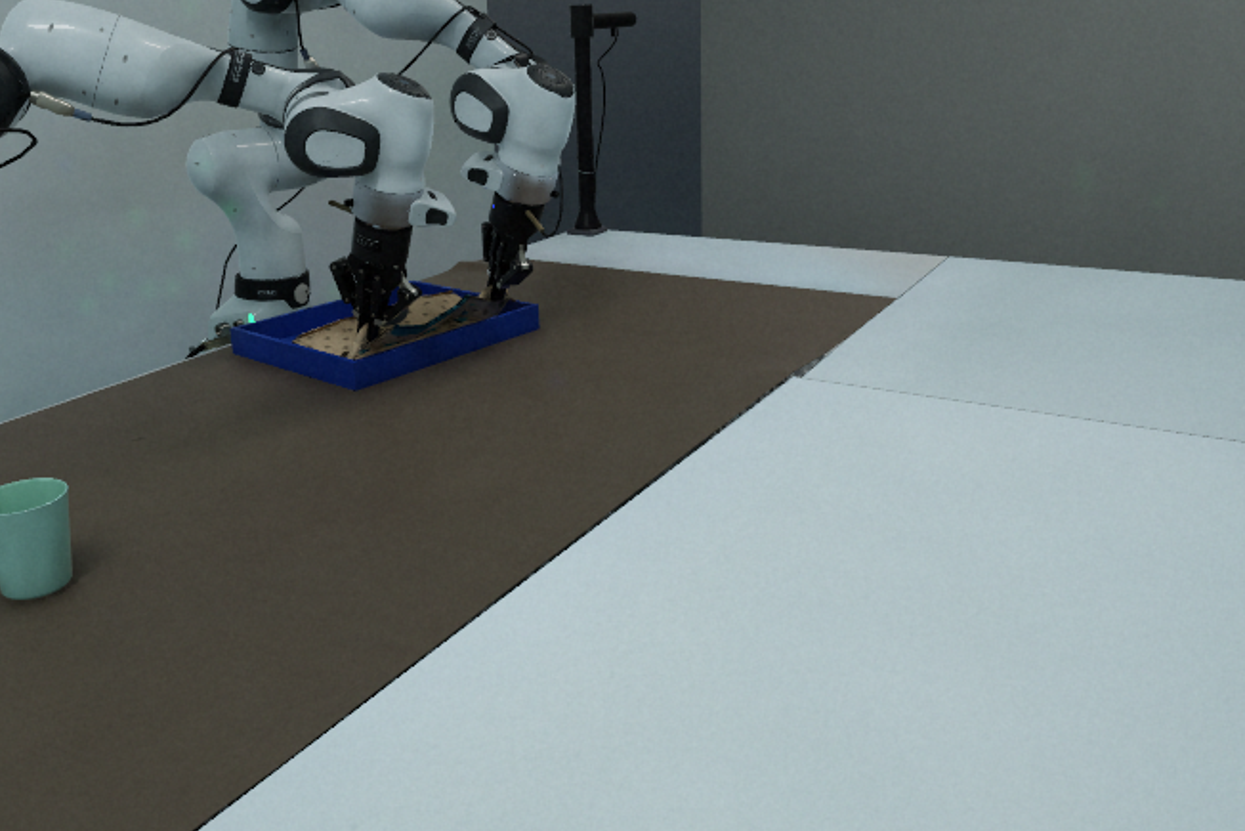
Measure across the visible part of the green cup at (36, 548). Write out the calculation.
Physical size ≈ 10.6 cm
Edge pixels: (14, 481), (51, 592)
Size in the image = sqrt((51 - 14)^2 + (592 - 481)^2) = 117 px
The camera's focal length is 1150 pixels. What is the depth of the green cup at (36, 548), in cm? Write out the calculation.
Distance from the camera = focal length * physical size / size in the image = 1150 * 10.6 / 117 = 104.2 cm
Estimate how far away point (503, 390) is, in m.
1.477
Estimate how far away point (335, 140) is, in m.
1.357
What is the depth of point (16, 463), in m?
1.299
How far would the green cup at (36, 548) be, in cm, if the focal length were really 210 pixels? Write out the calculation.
Distance from the camera = focal length * physical size / size in the image = 210 * 10.6 / 117 = 19.0 cm
